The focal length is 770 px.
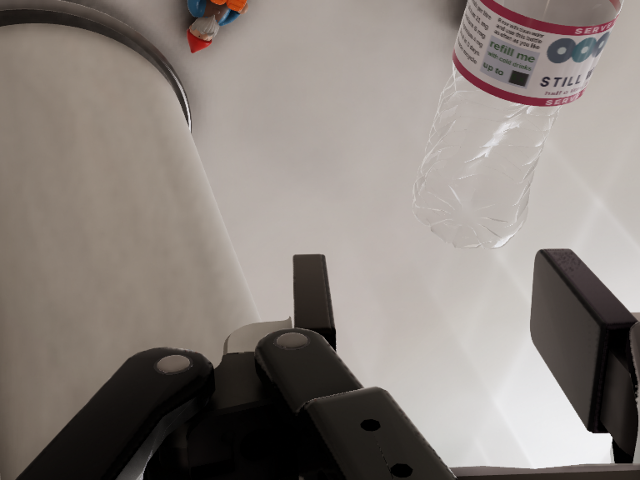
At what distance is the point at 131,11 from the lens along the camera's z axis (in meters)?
0.319

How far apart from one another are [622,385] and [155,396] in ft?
0.247

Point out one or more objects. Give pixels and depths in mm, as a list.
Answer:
- water bottle (492, 56): 337 mm

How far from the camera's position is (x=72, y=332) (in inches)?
7.57

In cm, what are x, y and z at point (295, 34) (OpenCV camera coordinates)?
(-1.1, -9.5, 35.2)

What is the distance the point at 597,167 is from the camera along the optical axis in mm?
490

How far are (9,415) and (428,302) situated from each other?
1.273 ft

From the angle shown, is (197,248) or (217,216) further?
(217,216)

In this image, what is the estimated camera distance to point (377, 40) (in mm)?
369

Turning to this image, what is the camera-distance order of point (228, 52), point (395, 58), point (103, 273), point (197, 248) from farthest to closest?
1. point (395, 58)
2. point (228, 52)
3. point (197, 248)
4. point (103, 273)

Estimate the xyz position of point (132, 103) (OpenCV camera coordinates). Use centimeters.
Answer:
(-6.9, -5.0, 27.9)

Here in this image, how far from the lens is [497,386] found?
25.63 inches

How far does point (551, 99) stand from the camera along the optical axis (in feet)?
1.128

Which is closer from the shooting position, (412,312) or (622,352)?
(622,352)

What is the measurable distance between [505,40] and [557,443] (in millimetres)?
553

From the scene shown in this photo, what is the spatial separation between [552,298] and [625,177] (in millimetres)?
386

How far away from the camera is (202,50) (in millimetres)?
342

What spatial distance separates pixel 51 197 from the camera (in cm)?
22.6
